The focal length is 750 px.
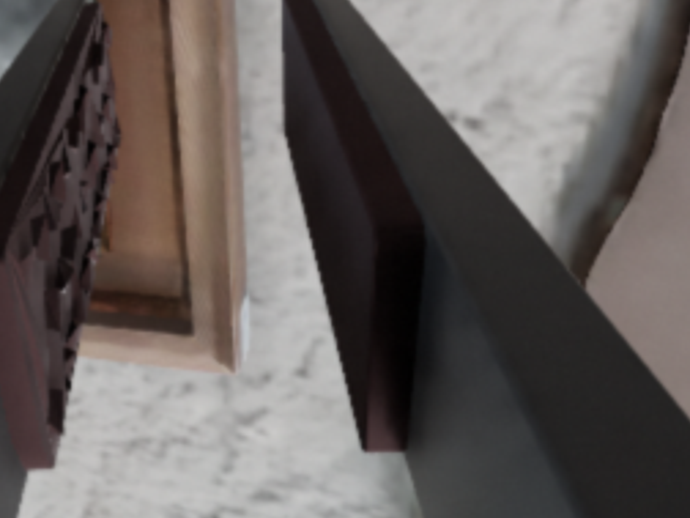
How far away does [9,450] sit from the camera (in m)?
0.049

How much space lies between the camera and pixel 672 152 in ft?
0.530

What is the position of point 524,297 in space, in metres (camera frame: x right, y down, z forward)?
(0.008, 0.002, 0.040)

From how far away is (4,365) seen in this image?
4.6 centimetres

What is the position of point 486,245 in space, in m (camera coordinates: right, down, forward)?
(0.007, -0.001, 0.044)

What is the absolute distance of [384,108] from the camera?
5.8cm

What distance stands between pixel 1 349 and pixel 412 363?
27 mm

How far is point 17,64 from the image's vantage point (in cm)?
6.5

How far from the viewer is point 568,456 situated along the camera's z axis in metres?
0.032

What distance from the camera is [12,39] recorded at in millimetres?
153

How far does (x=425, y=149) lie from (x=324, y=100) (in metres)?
0.012

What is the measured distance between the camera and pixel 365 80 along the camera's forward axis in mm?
63

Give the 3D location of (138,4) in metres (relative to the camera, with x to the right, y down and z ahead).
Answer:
(-0.047, -0.058, 0.158)

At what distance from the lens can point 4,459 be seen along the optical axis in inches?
1.87

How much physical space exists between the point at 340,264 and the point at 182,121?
115 mm

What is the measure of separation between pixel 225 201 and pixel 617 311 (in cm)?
8.7
